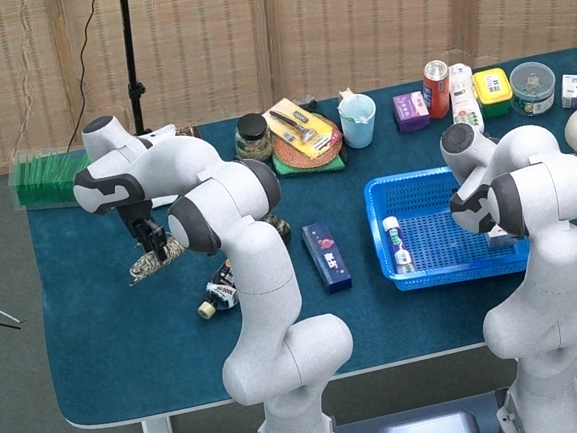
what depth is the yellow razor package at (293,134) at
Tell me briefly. About 4.58 meters.
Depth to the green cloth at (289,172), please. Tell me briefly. Roughly 4.53 meters.
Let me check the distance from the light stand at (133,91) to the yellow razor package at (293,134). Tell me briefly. They're about 0.52 meters apart.
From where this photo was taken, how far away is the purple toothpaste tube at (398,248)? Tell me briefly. That's 4.38 meters.
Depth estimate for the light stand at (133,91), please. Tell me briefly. 4.91 meters, roughly.
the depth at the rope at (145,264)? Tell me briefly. Approximately 4.27 meters.
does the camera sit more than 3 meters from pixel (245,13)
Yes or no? yes
